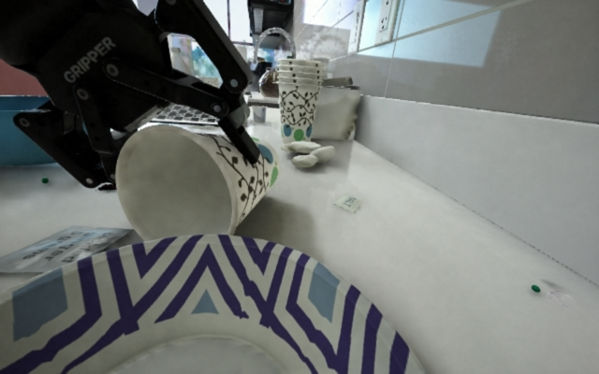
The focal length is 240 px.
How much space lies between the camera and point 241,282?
0.367 feet

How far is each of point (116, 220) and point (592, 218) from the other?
354 millimetres

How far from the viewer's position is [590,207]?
165 millimetres

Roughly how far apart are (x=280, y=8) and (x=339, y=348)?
2.115m

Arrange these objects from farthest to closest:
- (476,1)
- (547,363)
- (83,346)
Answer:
(476,1), (547,363), (83,346)

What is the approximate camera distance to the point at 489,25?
25.8cm

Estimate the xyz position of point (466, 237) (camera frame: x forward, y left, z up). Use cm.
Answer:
(20.6, -14.7, -4.5)

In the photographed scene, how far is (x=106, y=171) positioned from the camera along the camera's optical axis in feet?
0.546

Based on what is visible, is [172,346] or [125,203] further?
[125,203]

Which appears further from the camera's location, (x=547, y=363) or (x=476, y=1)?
(x=476, y=1)

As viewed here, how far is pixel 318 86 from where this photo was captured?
43.1 centimetres

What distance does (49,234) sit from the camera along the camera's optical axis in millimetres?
169

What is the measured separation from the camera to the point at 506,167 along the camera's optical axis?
22.0cm

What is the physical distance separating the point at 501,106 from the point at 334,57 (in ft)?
2.127

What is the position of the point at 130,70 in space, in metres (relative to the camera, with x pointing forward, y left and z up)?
(0.130, 0.094, 0.065)

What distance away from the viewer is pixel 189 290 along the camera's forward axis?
0.361 ft

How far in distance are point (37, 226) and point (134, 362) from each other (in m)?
0.156
